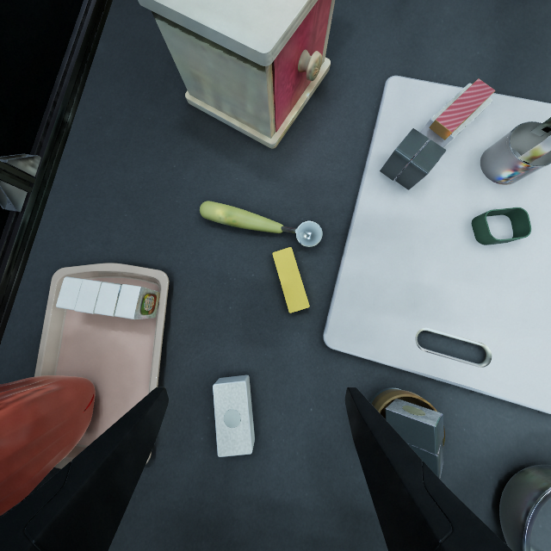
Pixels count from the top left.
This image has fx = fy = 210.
Tell me the distance between the camera and the silver cylinder at pixel x=530, y=144.

Roughly 0.248 meters.

I'd like to know the distance between the point at x=86, y=67 and the dark green ring at pixel x=482, y=229.

Roughly 0.574 meters.

From the camera, how far is the dark green ring at pixel x=482, y=229?

Roughly 0.238 meters.

